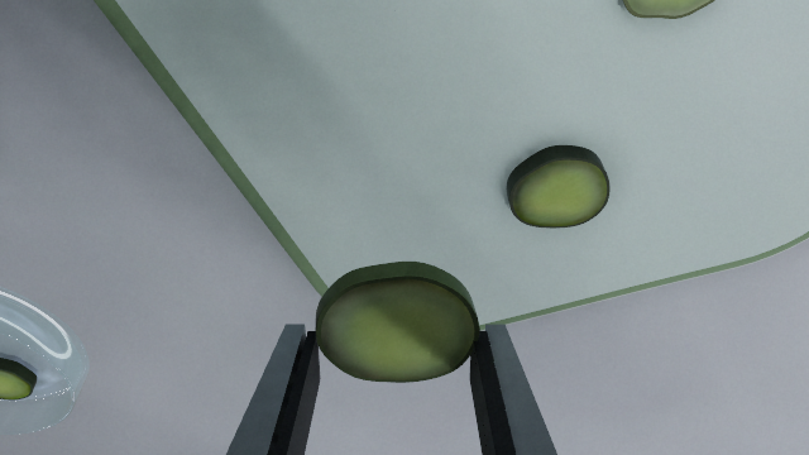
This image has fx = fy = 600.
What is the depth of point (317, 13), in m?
0.159
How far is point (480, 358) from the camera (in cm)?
11.5
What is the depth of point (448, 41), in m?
0.165
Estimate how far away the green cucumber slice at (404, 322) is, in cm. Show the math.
True size ≈ 3.2 cm
Edges: (316, 322), (479, 322)
Apparent size = 479 - 316 = 163 px
Distance from the camera = focal length · true size / apparent size = 600 · 3.2 / 163 = 11.8 cm
